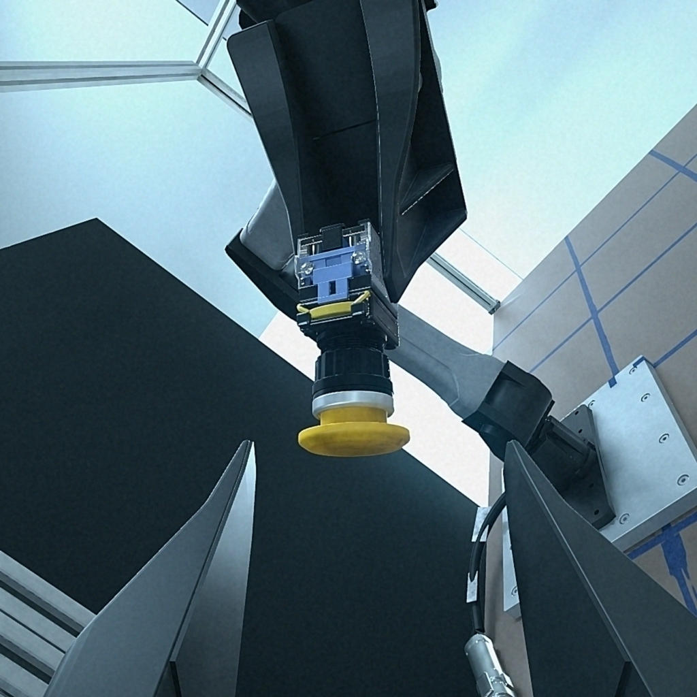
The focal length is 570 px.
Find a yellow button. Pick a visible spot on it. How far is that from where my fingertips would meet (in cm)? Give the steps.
Where the fingertips would meet: at (379, 457), depth ≈ 16.7 cm
Yellow button: at (347, 387), depth ≈ 18.7 cm
Ahead = object depth - fingertip depth = 18.7 - 16.7 = 2.0 cm
Right of the fingertips ≈ -0.9 cm
Down from the fingertips ≈ -1.9 cm
Distance = √(ahead² + right² + down²) = √(2.0² + (-0.9)² + (-1.9)²) = 2.9 cm
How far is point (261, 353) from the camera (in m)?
1.603
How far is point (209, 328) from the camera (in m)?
1.538
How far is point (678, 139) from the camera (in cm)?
111.6
